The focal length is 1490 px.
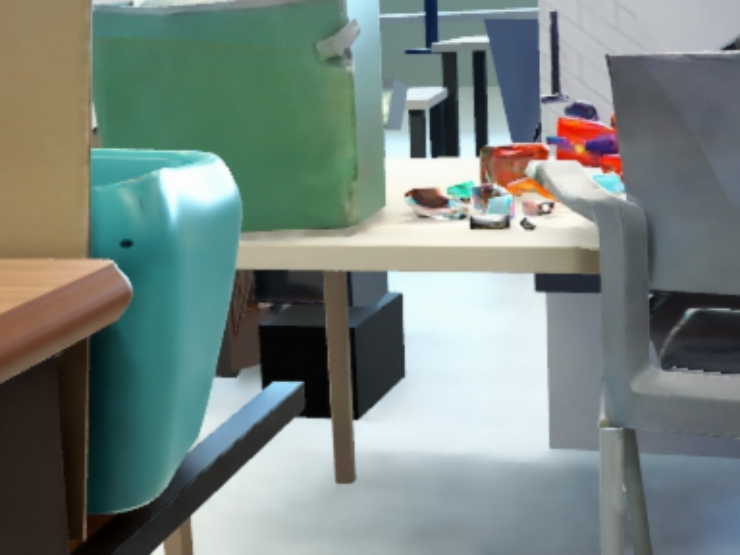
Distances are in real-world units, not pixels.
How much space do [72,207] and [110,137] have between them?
1.177 metres

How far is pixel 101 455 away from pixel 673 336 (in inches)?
43.03

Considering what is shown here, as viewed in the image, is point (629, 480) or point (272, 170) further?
point (629, 480)

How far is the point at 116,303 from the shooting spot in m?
0.668

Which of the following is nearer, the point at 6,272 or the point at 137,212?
the point at 6,272

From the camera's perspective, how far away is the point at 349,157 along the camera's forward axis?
6.015ft

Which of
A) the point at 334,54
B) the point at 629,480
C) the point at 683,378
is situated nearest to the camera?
the point at 683,378

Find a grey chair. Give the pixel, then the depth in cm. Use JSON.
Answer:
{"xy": [696, 114], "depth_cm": 153.4}

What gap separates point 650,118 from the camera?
1.555m

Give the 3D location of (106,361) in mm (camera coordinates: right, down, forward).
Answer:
(-128, 41, 724)

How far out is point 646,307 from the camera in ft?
5.281

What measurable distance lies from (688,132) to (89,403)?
96.8 centimetres

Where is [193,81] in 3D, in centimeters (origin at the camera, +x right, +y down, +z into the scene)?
(-21.3, -23.6, 179.6)

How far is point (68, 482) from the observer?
27.92 inches

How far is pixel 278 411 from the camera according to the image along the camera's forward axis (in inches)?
40.24

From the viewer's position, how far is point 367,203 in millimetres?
1901

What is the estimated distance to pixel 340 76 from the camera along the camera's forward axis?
1809mm

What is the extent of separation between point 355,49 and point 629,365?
1.733ft
